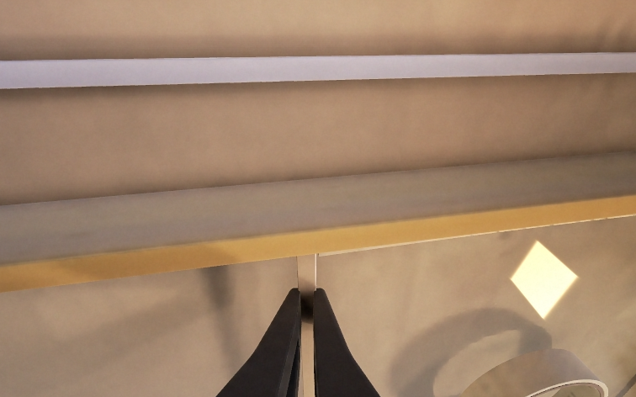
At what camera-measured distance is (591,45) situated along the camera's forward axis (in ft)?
0.306

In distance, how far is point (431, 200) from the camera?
8.3 centimetres

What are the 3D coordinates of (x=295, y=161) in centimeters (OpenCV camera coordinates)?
(-0.7, -1.2, 9.5)

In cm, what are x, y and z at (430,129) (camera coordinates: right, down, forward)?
(3.8, -2.3, 9.8)

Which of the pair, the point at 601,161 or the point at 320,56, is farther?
the point at 601,161

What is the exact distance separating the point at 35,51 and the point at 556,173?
0.152 m

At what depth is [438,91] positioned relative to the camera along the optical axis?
0.092 metres

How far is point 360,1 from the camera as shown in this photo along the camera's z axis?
0.077 metres

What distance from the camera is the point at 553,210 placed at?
0.081 meters

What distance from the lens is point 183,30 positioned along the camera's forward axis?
0.073m

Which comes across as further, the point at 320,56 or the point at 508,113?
the point at 508,113

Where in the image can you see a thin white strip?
(205,70)

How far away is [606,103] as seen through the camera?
0.342 ft

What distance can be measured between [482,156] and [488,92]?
23 millimetres

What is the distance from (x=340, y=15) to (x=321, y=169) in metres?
0.044

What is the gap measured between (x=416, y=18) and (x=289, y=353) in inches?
3.67

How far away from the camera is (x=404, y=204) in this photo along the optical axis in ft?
0.265
